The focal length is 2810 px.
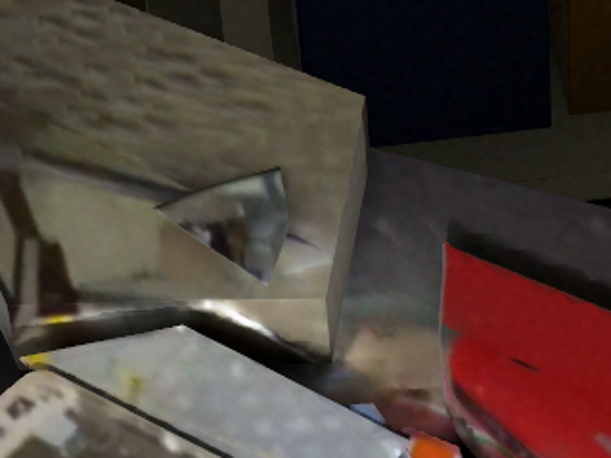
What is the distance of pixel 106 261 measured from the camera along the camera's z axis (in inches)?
37.26

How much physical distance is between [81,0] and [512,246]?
0.20 meters

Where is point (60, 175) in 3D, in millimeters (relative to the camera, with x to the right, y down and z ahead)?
(-86, -19, 982)

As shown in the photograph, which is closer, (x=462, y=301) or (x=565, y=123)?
(x=462, y=301)

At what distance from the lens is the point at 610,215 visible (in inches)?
39.03

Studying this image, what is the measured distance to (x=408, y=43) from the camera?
183.9 cm

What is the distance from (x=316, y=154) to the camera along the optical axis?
980 mm

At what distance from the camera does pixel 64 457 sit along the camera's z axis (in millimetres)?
846

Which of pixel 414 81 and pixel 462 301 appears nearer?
pixel 462 301

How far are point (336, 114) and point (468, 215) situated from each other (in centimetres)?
5.9

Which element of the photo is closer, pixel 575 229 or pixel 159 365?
pixel 159 365

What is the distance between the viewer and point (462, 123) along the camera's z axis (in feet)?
6.19

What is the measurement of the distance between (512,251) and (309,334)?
8.8 cm

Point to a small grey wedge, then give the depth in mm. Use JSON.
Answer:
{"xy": [221, 223], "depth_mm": 945}

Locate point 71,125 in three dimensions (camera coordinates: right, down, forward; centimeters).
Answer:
(-8.3, -3.7, 100.2)

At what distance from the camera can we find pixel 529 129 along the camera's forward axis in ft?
6.22

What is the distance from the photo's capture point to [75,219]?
3.162 ft

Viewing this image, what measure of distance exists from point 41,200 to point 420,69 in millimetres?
902
